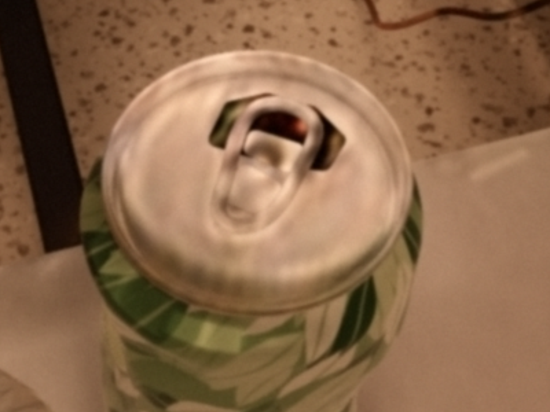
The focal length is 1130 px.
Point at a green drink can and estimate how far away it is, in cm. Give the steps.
Position in the image: (211, 338)
Opposite edges: (102, 301), (417, 258)
Apparent size = sqrt((417 - 102)^2 + (301 - 258)^2) = 318 px
True size: about 5.5 cm
Depth = focal length * true size / apparent size = 1130 * 5.5 / 318 = 19.5 cm
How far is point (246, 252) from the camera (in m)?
0.19
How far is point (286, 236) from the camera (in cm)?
18.8
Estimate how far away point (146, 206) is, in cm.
19.1
